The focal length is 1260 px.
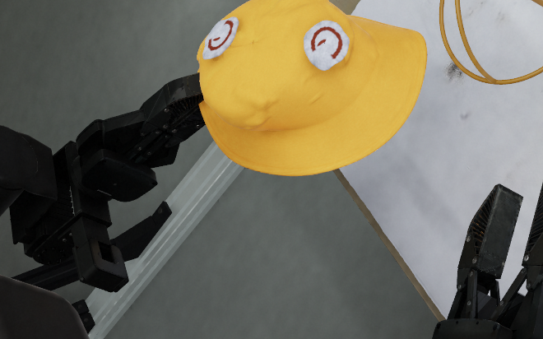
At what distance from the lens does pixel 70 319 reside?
3.185 ft

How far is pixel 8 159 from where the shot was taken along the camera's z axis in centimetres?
125.1

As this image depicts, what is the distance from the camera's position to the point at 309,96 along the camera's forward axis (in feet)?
3.607

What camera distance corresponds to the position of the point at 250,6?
1145 mm

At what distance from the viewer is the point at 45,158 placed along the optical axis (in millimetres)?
1295

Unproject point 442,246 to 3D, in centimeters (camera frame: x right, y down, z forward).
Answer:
(17.1, 7.7, 125.7)

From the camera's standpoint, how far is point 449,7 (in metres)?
1.331

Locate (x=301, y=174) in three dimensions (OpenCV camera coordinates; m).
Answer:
(0.027, 0.004, 1.133)

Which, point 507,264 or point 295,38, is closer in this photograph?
point 295,38

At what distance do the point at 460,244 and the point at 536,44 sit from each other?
0.692ft

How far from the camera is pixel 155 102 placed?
1.238 metres

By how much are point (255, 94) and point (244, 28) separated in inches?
2.72

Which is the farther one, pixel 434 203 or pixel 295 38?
pixel 434 203

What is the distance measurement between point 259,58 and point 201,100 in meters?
0.134

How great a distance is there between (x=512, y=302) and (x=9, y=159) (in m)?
0.562

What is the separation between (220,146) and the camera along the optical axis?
1.198 m

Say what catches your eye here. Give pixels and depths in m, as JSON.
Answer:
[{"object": "yellow bucket hat", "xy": [323, 81], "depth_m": 1.096}]
